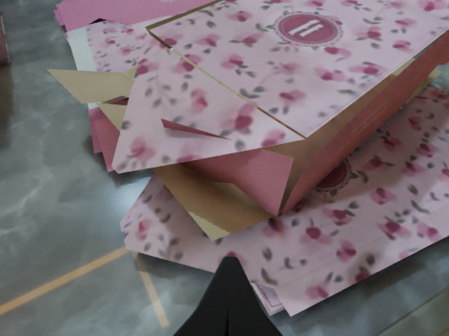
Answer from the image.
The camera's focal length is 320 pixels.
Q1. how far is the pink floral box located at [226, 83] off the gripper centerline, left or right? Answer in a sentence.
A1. My estimate is 3 millimetres left.

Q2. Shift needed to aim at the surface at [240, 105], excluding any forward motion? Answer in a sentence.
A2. Correction is 4 millimetres right and 38 millimetres up.

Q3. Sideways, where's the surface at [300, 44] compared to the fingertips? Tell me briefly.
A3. Best guess: 38 millimetres right.

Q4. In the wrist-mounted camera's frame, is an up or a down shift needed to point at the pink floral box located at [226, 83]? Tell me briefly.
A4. Up in the wrist-cam view.

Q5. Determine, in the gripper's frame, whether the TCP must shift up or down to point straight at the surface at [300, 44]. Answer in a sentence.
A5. Move up.

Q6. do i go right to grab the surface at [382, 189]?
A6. yes

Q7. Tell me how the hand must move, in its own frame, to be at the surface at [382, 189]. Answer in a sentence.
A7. It's 97 millimetres right, 26 millimetres down and 100 millimetres forward in the gripper's frame.

